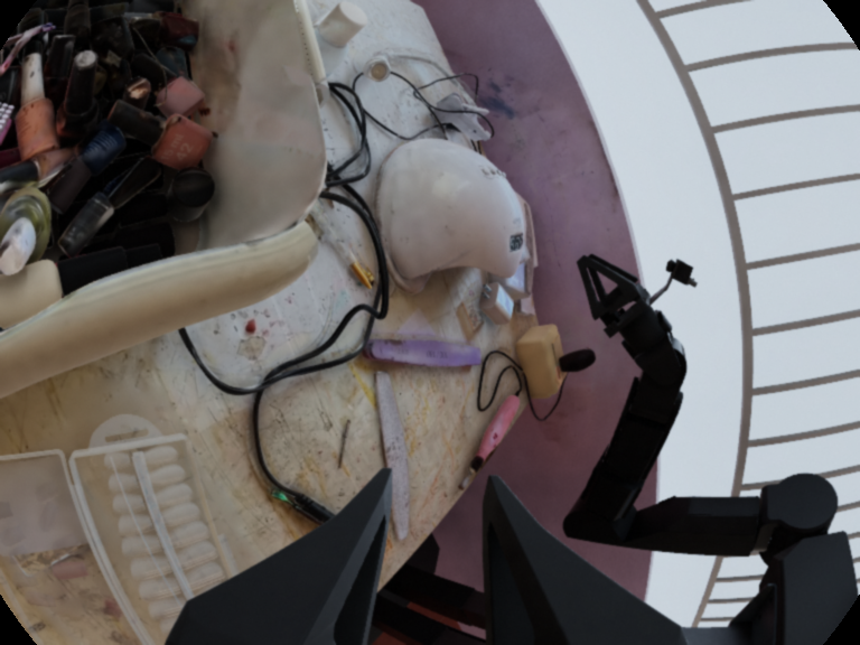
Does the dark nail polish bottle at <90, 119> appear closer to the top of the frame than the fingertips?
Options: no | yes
yes
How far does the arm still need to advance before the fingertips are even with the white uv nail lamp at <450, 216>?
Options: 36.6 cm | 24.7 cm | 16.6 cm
24.7 cm
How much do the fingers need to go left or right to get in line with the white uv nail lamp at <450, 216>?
0.3 cm right.
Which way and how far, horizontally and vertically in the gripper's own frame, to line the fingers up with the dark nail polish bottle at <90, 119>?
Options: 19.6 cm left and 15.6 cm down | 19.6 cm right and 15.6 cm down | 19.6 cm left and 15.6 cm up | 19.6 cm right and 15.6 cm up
19.6 cm left and 15.6 cm up
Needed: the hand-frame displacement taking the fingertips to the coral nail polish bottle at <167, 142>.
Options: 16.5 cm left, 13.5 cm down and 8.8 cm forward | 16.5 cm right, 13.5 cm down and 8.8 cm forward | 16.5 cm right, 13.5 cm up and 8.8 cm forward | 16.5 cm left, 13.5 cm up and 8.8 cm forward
16.5 cm left, 13.5 cm up and 8.8 cm forward
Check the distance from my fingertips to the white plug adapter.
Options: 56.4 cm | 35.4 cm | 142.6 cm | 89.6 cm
35.4 cm
